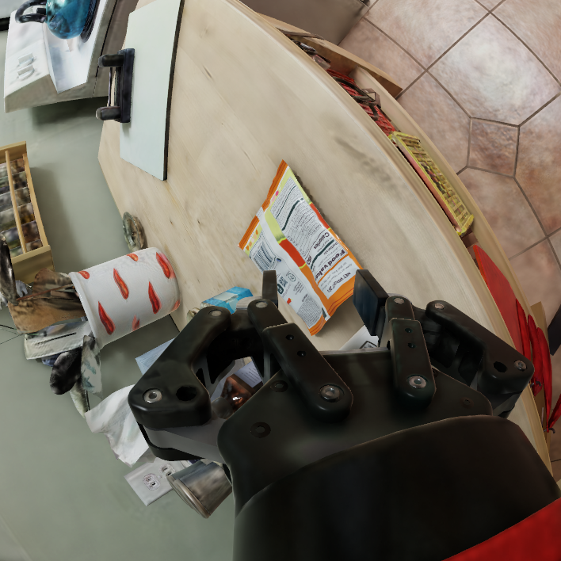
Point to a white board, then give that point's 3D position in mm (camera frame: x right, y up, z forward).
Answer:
(149, 106), at (-205, 274, 384)

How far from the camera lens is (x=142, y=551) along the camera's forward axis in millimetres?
350

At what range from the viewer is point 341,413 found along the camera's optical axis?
68 millimetres

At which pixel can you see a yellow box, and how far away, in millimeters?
(457, 207), 555 millimeters

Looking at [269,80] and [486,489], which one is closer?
[486,489]

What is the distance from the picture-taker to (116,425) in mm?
354

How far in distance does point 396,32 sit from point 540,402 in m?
1.260

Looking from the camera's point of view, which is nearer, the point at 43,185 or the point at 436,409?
the point at 436,409

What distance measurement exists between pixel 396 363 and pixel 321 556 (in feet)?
0.211

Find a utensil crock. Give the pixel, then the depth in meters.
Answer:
(109, 296), 0.421 meters

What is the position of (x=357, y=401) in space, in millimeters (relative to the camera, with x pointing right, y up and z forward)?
(22, -34, 78)

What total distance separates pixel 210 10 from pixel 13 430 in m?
0.713

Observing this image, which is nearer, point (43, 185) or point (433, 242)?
point (433, 242)

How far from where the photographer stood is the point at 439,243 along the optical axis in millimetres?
203

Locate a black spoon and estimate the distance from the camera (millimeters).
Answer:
(66, 372), 384 millimeters

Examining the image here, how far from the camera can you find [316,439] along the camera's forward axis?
0.066 m

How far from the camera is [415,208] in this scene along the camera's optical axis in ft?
0.676

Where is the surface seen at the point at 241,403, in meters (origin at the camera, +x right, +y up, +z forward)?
(-0.040, -0.127, 0.289)

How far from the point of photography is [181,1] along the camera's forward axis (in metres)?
0.261

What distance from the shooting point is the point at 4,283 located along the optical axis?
0.297 m

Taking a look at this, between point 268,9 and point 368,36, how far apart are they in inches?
17.97
